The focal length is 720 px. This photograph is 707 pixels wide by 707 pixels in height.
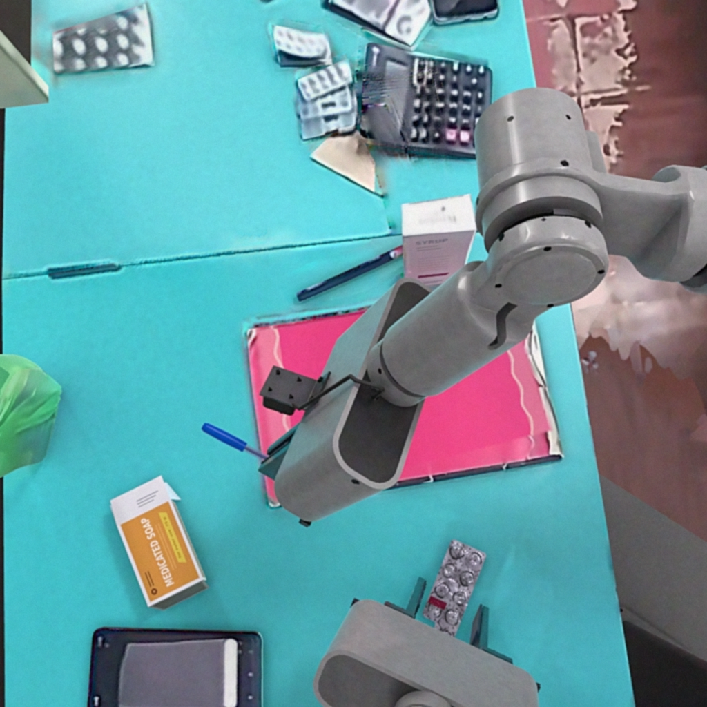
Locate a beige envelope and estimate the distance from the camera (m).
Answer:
(343, 153), 0.802 m

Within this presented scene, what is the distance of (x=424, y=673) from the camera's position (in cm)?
51.3

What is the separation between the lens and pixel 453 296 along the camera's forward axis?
1.252 ft

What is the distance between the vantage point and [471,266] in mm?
391

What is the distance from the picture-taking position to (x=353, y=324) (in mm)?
540

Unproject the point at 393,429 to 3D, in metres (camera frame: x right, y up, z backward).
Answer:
(0.024, -0.046, -0.444)

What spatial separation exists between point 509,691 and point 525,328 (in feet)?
0.971

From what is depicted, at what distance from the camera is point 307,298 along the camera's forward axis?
76.6 centimetres

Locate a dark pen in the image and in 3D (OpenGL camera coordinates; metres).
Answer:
(322,286), at (-0.033, 0.071, -0.762)

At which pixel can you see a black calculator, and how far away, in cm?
(392, 96), 79.5 cm

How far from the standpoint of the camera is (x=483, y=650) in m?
0.583

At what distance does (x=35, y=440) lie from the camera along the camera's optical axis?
697mm

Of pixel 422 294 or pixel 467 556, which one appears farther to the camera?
pixel 467 556

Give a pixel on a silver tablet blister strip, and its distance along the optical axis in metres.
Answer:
(464,576), 0.694 metres

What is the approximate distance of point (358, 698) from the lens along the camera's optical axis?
50.8cm

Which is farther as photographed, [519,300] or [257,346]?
[257,346]

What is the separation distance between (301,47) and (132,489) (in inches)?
20.44

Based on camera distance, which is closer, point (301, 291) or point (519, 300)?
point (519, 300)

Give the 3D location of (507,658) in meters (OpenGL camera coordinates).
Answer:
(0.124, -0.245, -0.583)

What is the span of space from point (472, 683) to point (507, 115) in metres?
0.390

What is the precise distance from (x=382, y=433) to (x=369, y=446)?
1.4 cm
